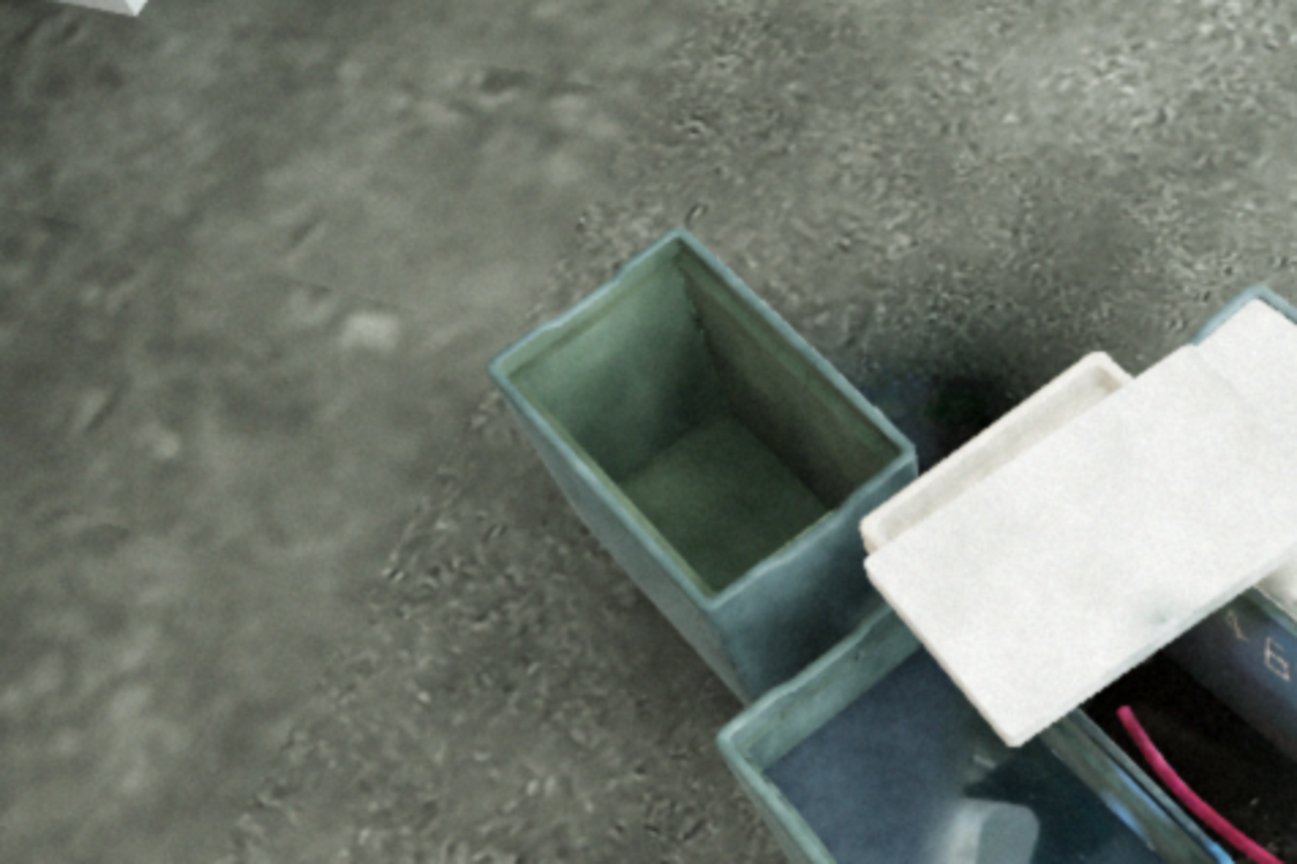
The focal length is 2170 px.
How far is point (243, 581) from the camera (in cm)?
385.9
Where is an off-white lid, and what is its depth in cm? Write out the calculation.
Position in the image: (1009, 565)
Edge pixels: (934, 657), (1275, 423)
Size in the image = sqrt((1275 - 934)**2 + (657 - 423)**2) = 414 px
Real size ~ 56.5 cm
Depth = focal length * real size / size in the image = 2170 * 56.5 / 414 = 296.1 cm
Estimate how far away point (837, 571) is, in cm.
320.1
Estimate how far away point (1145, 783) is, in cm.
280.2
